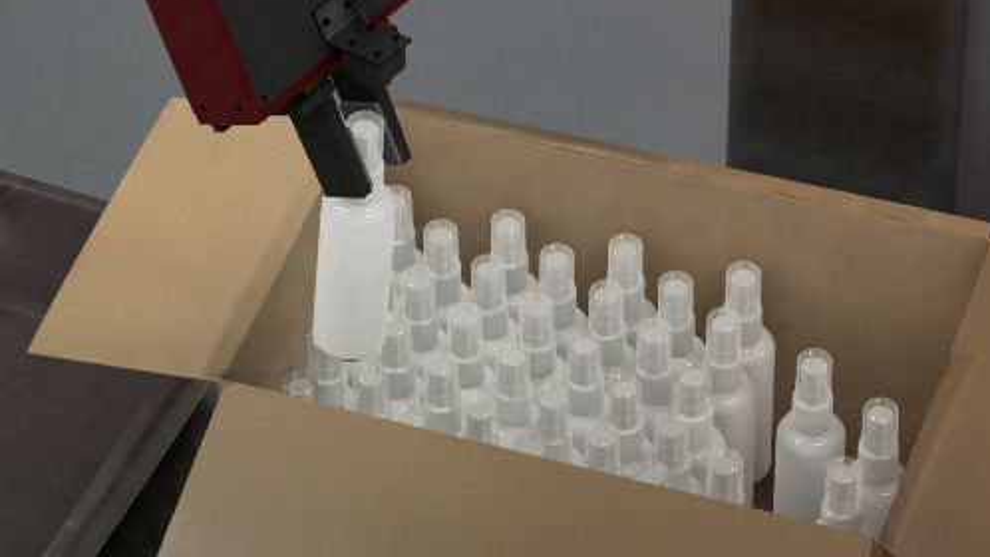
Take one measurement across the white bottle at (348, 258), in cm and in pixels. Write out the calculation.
Actual span ≈ 3.8 cm
Edge pixels: (318, 256), (391, 261)
Span in pixels = √((391 - 318)² + (261 - 256)²) = 73 px
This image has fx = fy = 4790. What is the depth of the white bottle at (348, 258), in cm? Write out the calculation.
Depth = focal length · actual span / span in pixels = 4790 · 3.8 / 73 = 249.3 cm
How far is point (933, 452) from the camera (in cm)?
256.1
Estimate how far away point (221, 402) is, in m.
2.582
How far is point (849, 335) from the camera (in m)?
2.766
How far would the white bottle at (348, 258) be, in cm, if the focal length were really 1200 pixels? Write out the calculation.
Depth = focal length · actual span / span in pixels = 1200 · 3.8 / 73 = 62.5 cm
